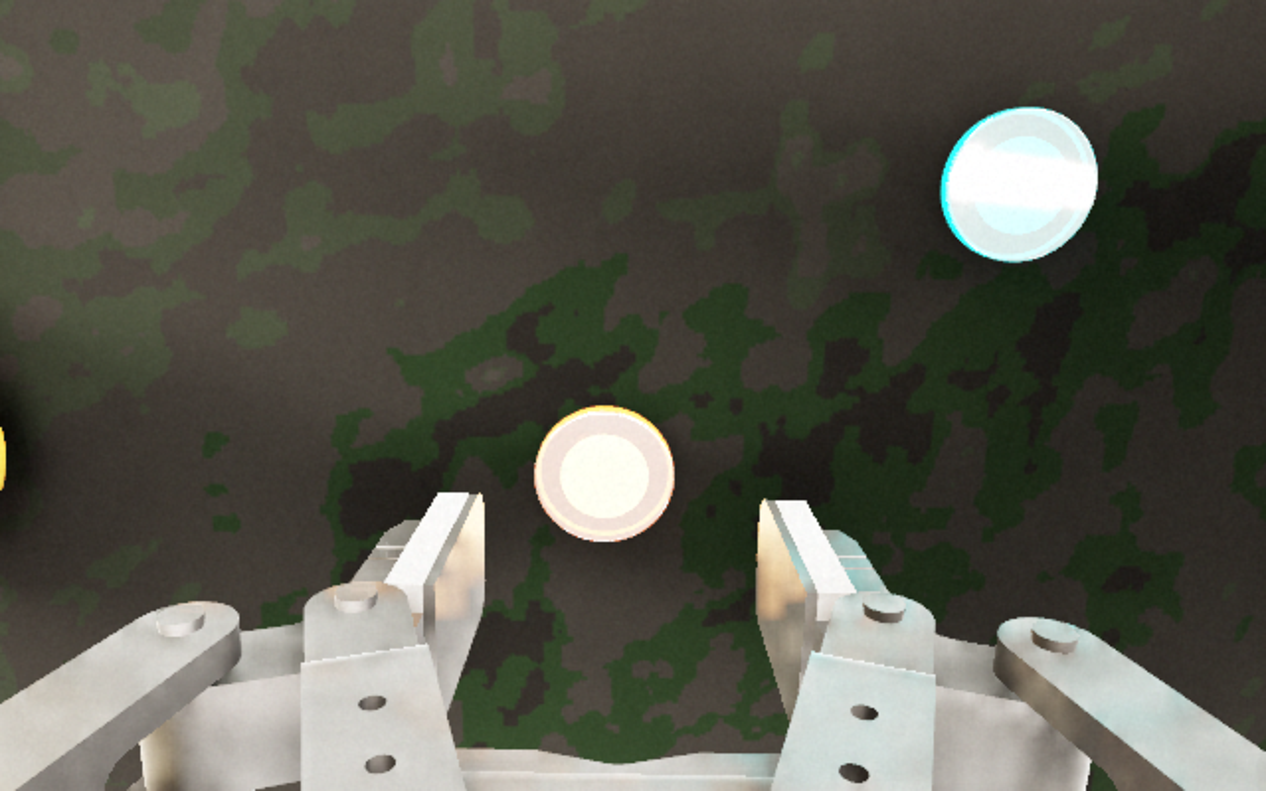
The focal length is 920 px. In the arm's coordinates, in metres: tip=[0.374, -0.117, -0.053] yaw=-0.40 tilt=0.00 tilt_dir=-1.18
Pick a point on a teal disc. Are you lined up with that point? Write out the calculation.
Teal disc: at (997, 167)
Spot straight below the gripper: (622, 482)
Error right in the picture ≈ 0.069 m
Error up in the picture ≈ 0.065 m
Picture right, in the arm's axes = (cos(yaw), sin(yaw)) = (cos(-0.40), sin(-0.40)) = (0.921, -0.389)
Picture up, in the arm's axes = (-sin(yaw), cos(yaw)) = (0.389, 0.921)
Move = error right · picture right + error up · picture up = 0.069 · (0.921, -0.389) + 0.065 · (0.389, 0.921) = (0.089, 0.033) m
New position = tip + move = (0.374, -0.117) + (0.089, 0.033) = (0.463, -0.084) m
Length of the move = √(0.089² + 0.033²) = 0.095 m
Lined up (within 0.02 m)? 0.095 ≥ 0.02, so no
